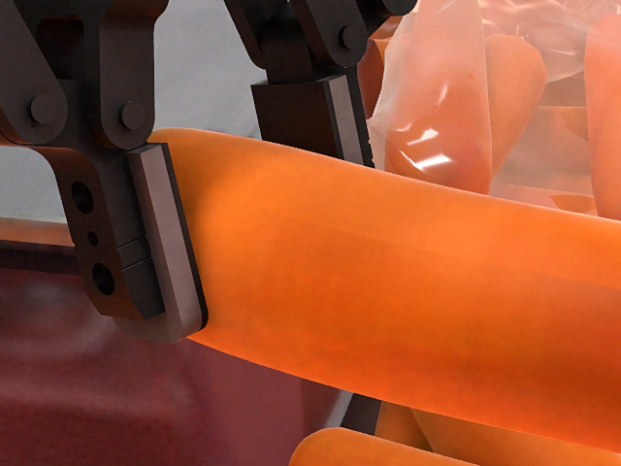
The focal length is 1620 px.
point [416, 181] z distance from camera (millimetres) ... 300
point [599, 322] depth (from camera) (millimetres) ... 259
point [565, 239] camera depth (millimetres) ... 270
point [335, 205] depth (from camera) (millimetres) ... 293
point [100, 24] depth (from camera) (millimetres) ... 284
